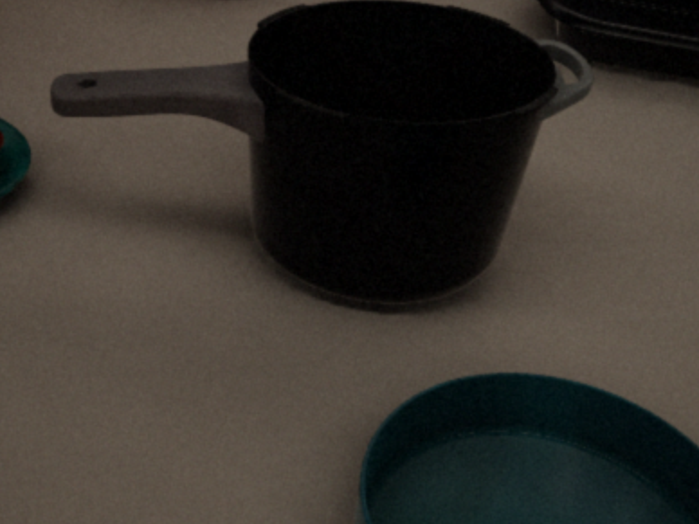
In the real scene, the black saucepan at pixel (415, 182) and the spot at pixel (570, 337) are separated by 9.5 cm, point to point.
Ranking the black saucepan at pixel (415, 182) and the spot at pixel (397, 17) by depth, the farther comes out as the spot at pixel (397, 17).
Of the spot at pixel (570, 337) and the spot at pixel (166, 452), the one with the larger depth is the spot at pixel (570, 337).
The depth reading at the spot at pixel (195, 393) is 36.6 cm.
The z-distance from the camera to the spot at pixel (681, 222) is 50.6 cm.
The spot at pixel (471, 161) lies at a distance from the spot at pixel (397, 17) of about 10.8 cm.
